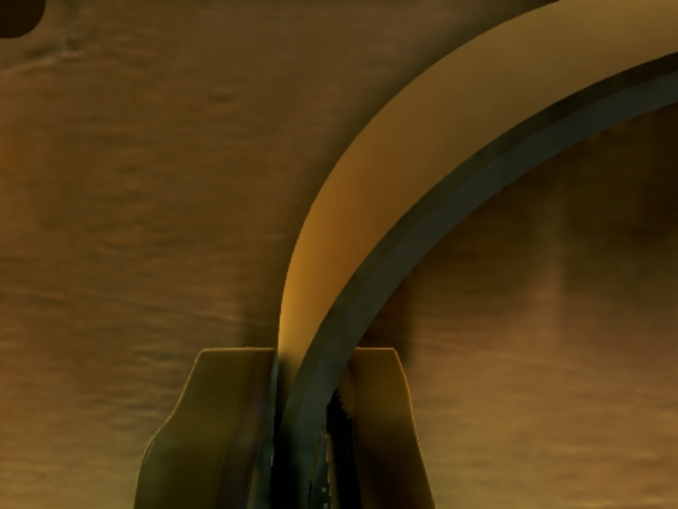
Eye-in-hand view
Euclidean distance pixel (x=420, y=0) to pixel (x=657, y=84) (centimetres): 4
pixel (x=349, y=68) z-depth (centimetres): 9
distance camera to pixel (x=256, y=492) (centimetres): 6
lens-to-pixel (x=536, y=132) distance (centimetres): 6
depth to pixel (x=657, y=84) (centimetres): 6
